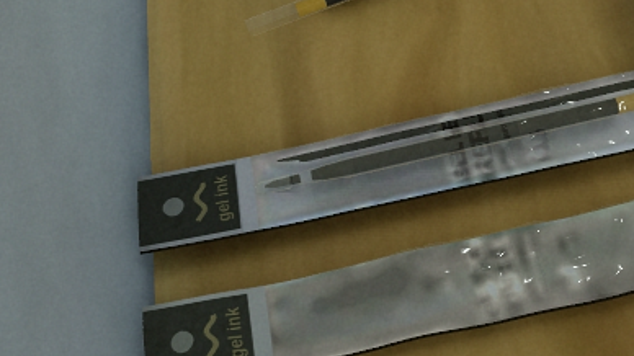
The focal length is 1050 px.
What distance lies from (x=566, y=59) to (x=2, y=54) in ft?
0.539

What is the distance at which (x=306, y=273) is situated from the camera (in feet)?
0.957

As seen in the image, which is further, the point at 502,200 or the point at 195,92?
the point at 195,92

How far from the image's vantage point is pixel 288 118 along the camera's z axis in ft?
1.051

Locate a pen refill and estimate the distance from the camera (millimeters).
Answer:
(276, 18), 336 millimeters

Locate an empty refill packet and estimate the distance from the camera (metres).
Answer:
[531,257], 0.275 metres

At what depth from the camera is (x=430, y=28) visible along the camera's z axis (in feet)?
1.072

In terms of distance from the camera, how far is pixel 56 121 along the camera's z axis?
253mm

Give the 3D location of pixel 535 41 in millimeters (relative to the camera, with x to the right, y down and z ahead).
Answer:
(66, -41, 316)

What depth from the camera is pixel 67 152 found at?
0.841ft

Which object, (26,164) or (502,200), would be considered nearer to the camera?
(26,164)

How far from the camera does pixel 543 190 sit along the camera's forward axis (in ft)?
0.950

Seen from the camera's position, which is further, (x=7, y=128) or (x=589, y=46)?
(x=589, y=46)

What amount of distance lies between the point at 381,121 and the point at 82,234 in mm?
100

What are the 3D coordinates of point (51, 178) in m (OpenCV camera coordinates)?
(-0.061, 0.000, 0.242)

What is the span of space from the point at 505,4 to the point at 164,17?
0.113 m

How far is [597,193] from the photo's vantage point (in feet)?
0.937

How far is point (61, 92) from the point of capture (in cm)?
26.0
